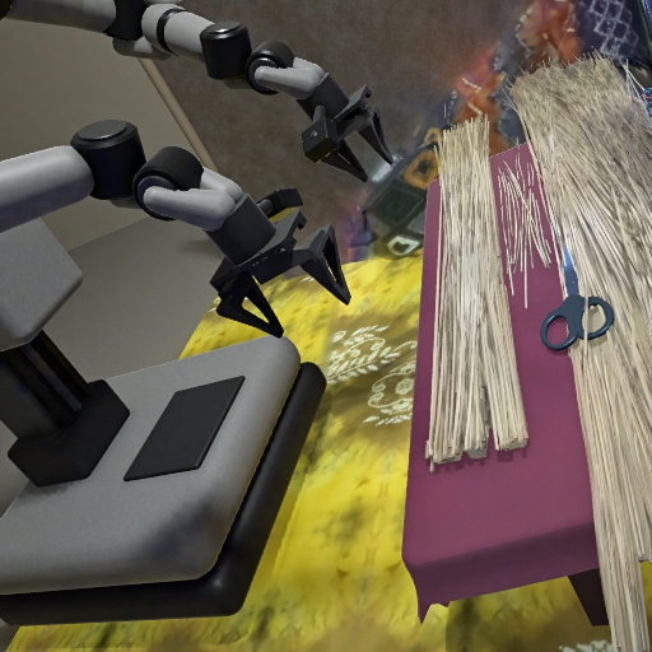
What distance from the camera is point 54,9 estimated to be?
104.3 centimetres

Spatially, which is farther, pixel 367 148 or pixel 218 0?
pixel 367 148

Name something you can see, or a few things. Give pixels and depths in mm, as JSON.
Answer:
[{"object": "long thin stick", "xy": [586, 322], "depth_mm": 734}]

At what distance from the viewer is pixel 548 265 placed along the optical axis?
88.5 centimetres

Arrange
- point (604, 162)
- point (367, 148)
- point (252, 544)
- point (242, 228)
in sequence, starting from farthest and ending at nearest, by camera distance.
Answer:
point (367, 148) → point (252, 544) → point (604, 162) → point (242, 228)

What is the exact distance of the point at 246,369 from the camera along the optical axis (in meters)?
1.210

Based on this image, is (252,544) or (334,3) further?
(334,3)

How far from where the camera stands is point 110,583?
103.2cm

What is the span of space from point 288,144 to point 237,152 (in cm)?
13.8

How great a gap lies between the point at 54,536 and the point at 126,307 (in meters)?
1.348

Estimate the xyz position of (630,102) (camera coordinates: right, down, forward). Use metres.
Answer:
(0.440, -0.323, 1.053)

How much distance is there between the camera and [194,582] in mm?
988

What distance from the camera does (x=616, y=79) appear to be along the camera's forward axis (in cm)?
117.9

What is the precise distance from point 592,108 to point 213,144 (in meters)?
1.001

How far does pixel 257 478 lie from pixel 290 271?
2.953 feet

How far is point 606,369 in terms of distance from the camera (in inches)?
27.30

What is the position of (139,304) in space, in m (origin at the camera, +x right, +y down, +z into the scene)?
(-0.592, -0.067, 2.316)

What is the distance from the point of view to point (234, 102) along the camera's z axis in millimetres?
1751
